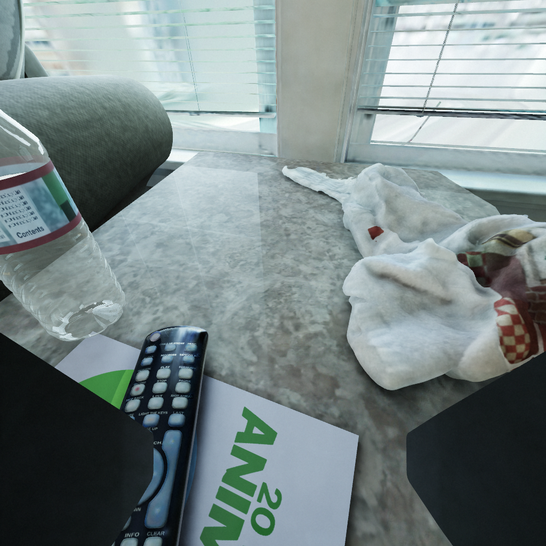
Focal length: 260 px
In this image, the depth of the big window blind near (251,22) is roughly 50.5 centimetres.
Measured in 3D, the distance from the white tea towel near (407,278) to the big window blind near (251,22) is 57.9 centimetres.
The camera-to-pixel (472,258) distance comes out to 22.9 centimetres.
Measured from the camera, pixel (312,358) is 21.4 centimetres away.
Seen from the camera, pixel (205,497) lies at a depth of 14.8 centimetres.
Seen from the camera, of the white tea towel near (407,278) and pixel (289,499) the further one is the white tea towel near (407,278).
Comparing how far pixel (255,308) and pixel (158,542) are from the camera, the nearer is pixel (158,542).
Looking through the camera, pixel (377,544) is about 13.7 centimetres away.
